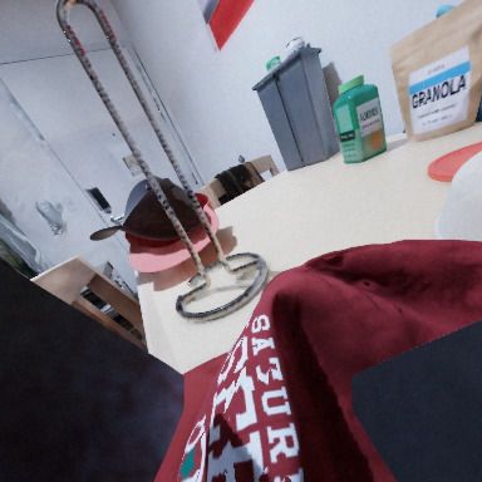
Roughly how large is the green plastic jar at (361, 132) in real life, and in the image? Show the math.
True size ≈ 17.4 cm
Edge pixels: (353, 88), (367, 160)
Size in pixels = sqrt((367 - 353)^2 + (160 - 88)^2) = 73 px
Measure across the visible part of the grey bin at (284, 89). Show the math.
True size ≈ 23.6 cm
Edge pixels: (267, 117), (328, 99)
Size in pixels = sqrt((328 - 267)^2 + (117 - 99)^2) = 64 px
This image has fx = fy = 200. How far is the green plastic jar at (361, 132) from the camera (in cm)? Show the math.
Distance from the camera = focal length * true size / size in pixels = 200 * 17.4 / 73 = 47.7 cm
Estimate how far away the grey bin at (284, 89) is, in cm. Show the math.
Distance from the camera = focal length * true size / size in pixels = 200 * 23.6 / 64 = 73.8 cm
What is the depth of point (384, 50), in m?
0.623
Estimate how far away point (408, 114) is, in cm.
49.0
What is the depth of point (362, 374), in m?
0.064
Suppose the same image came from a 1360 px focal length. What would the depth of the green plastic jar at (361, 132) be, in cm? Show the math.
Distance from the camera = focal length * true size / size in pixels = 1360 * 17.4 / 73 = 324.2 cm
